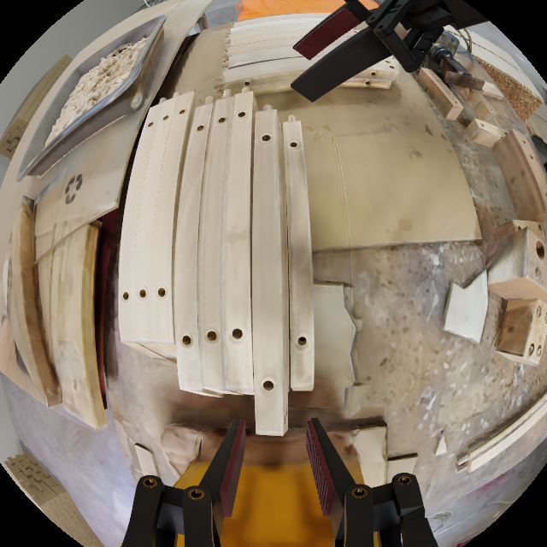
Operator: In terms of distance to the camera, which is greater: the small wooden block located at (519, 326) or the surface at (32, 263)?
Options: the small wooden block located at (519, 326) | the surface at (32, 263)
Robot: the surface at (32, 263)
Operator: In terms of distance to the camera, which is greater: the surface at (149, 97) or the pale wooden slat located at (268, 263)?
Options: the pale wooden slat located at (268, 263) | the surface at (149, 97)
Robot: the surface at (149, 97)
Operator: In terms of distance to the camera, which is greater: the surface at (85, 417) or the surface at (308, 498)?
Options: the surface at (85, 417) | the surface at (308, 498)
Robot: the surface at (85, 417)
Operator: In terms of distance to the camera, which is greater: the surface at (197, 77) or the surface at (159, 287)?
Options: the surface at (159, 287) | the surface at (197, 77)
Robot: the surface at (197, 77)
Operator: What's the range from the camera to the surface at (249, 500)?
Options: 14.2 centimeters | 7.0 centimeters
Robot: 14.2 centimeters
Operator: I want to know how far the surface at (149, 97) is from the small wooden block located at (519, 326).
Options: 59.4 centimeters | 92.4 centimeters
Robot: 59.4 centimeters
Operator: So how far is the surface at (159, 287) from the pale wooden slat located at (268, 263)?
Options: 13.9 centimeters | 8.9 centimeters | 21.8 centimeters
Robot: 8.9 centimeters
